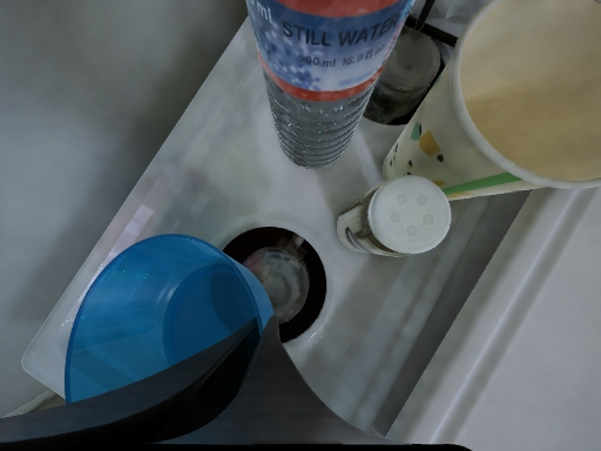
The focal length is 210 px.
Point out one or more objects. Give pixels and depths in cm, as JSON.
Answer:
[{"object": "spice jar", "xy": [356, 220], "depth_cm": 11.9}, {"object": "black stove grate", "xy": [420, 24], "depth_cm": 17.1}]

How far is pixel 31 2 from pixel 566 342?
34.3cm

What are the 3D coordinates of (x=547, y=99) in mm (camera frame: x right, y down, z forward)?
(139, -71, 118)

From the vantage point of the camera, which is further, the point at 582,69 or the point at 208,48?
the point at 208,48

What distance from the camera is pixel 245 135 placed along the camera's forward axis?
19.7 cm

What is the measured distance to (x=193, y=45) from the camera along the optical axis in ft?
0.668

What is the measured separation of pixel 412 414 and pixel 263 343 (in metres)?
0.111

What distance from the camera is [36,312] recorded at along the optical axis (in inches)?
7.66

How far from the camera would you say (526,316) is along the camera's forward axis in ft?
0.388

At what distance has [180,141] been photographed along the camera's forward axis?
17.2 cm

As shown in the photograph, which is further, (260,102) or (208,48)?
(208,48)

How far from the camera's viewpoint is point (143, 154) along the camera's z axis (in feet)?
0.702

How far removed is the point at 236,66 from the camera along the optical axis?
0.180 metres

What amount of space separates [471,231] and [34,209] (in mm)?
332

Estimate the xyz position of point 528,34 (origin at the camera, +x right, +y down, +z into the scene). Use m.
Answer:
(0.114, -0.095, 0.104)

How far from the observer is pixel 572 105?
0.360 feet

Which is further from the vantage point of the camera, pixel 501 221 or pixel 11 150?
pixel 501 221

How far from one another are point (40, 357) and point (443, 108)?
0.309m
